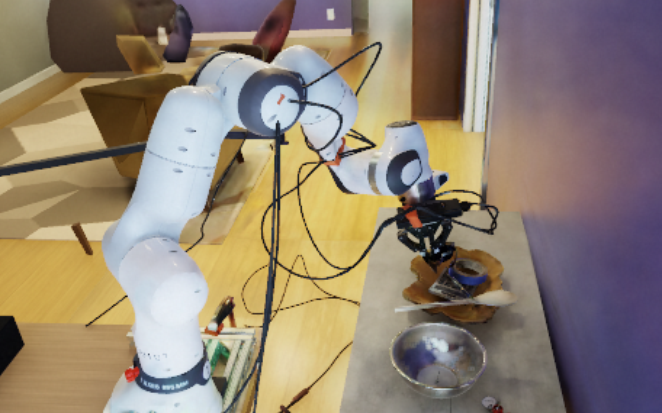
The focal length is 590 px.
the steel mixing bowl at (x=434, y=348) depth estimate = 4.3 feet
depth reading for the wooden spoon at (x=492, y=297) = 4.6 feet
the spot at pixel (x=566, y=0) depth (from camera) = 4.1 feet
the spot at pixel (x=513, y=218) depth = 6.0 feet
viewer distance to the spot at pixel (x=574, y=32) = 3.9 feet
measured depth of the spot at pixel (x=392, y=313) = 4.8 feet
